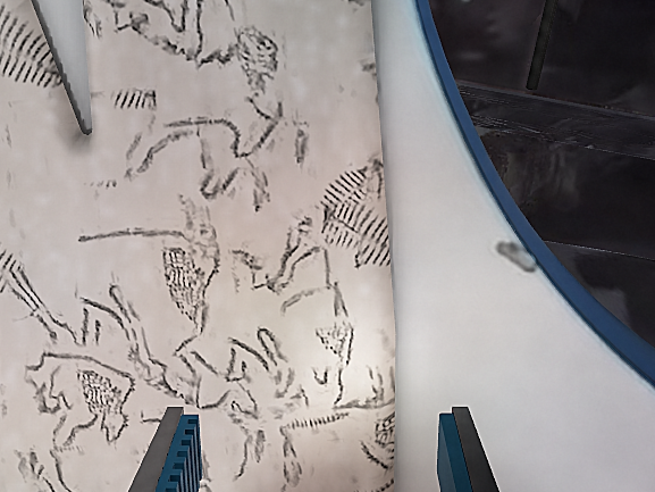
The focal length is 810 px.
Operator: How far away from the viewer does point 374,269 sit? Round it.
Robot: About 25 cm
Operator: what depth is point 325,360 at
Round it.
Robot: About 27 cm
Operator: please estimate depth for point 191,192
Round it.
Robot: About 26 cm
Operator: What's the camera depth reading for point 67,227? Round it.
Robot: About 27 cm
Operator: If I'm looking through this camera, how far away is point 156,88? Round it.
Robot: About 25 cm
